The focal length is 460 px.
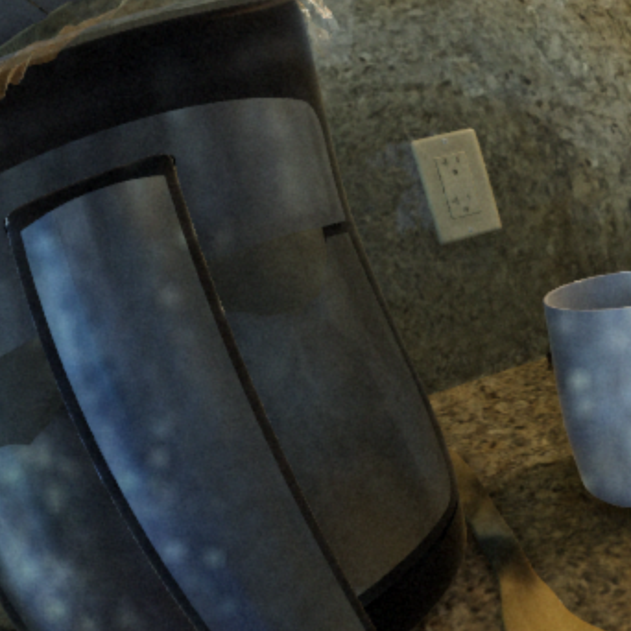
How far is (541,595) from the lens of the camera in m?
0.169

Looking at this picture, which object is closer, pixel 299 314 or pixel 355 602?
pixel 355 602

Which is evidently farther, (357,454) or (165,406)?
(357,454)

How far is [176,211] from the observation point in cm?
9.0

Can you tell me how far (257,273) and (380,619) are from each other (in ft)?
0.482

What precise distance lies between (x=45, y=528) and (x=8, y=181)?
0.345 feet

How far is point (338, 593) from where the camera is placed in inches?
3.55

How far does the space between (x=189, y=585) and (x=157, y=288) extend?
2.23 inches

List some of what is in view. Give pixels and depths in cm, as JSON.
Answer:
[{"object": "white mug", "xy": [620, 403], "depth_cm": 18.4}, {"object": "black air fryer", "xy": [189, 327], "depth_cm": 8.4}]

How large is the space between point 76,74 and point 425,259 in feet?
1.279

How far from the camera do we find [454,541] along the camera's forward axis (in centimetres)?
19.9

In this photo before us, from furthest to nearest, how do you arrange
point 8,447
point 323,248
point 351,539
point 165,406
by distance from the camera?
point 323,248 → point 351,539 → point 8,447 → point 165,406

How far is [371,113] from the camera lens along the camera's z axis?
0.444 metres

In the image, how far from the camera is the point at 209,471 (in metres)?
0.080

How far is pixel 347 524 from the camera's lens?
15.4cm

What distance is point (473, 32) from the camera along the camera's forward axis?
423mm

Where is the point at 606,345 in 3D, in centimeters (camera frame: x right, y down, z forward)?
(13.3, 1.0, 18.4)

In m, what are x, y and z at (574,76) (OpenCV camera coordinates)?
(0.267, -0.287, 0.423)
